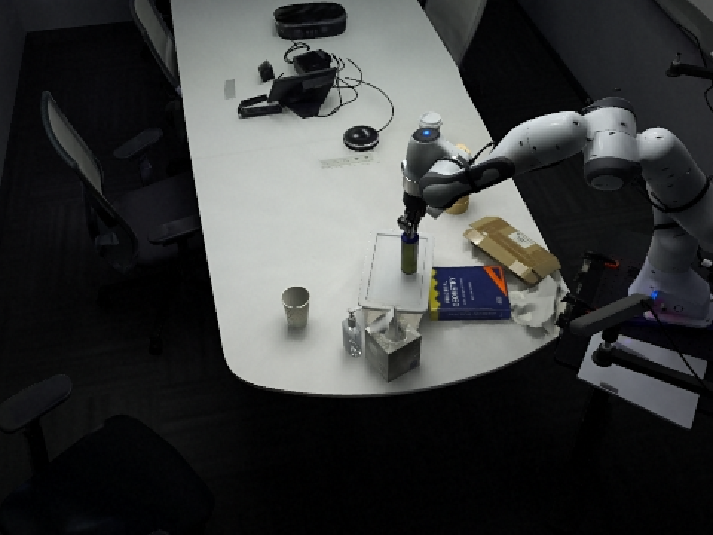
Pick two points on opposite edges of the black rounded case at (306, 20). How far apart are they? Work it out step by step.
True size ≈ 32.8 cm
Endpoints: (275, 24), (347, 17)
Size in the image = √((347 − 275)² + (24 − 17)²) = 72 px
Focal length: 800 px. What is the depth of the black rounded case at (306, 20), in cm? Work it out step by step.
Depth = focal length × true size / size in the image = 800 × 32.8 / 72 = 364.4 cm
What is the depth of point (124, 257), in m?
3.028
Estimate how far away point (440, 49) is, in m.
3.521
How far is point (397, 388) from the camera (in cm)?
223.0
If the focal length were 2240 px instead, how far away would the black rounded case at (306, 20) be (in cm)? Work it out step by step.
Depth = focal length × true size / size in the image = 2240 × 32.8 / 72 = 1020.4 cm
